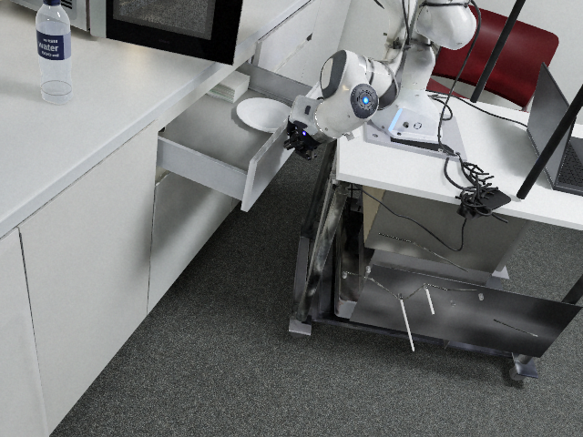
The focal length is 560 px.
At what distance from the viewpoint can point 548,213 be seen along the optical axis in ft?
5.00

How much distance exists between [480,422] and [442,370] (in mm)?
211

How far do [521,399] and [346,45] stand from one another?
1898 millimetres

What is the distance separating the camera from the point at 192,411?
5.534 feet

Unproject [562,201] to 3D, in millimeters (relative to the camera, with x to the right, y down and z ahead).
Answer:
(764, -47, 1582)

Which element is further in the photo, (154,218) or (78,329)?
(154,218)

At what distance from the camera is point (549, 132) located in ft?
5.37

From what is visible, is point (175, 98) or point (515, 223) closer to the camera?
point (175, 98)

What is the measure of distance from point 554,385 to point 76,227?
1.78 metres

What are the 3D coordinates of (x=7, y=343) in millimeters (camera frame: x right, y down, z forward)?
(-540, 238, 1067)

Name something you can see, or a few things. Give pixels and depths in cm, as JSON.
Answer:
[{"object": "water bottle", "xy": [47, 26], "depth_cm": 105.4}]

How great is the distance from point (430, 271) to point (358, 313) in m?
0.27

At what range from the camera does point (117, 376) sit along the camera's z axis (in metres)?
1.72

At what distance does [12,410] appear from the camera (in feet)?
3.88

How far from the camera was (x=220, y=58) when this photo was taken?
141.9 centimetres

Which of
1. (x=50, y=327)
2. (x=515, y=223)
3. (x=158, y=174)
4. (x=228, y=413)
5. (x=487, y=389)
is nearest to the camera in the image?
(x=50, y=327)

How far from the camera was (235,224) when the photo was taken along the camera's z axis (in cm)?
235.8

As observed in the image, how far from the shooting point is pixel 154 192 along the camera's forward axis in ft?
4.72
